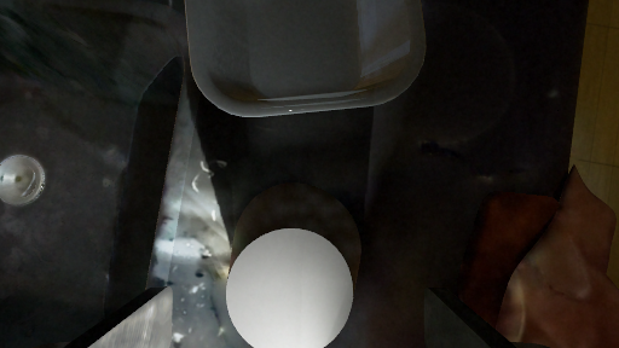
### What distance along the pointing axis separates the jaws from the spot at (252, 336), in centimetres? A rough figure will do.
approx. 1 cm

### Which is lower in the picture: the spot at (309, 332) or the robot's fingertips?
the spot at (309, 332)

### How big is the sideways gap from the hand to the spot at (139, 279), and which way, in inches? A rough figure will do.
7 in left

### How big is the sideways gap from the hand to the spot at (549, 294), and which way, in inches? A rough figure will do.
5 in right

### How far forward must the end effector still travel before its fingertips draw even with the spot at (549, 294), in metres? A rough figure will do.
approx. 0.03 m

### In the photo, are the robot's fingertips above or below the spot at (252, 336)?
above

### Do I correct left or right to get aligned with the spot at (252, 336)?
left

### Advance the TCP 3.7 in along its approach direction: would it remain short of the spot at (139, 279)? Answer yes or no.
yes

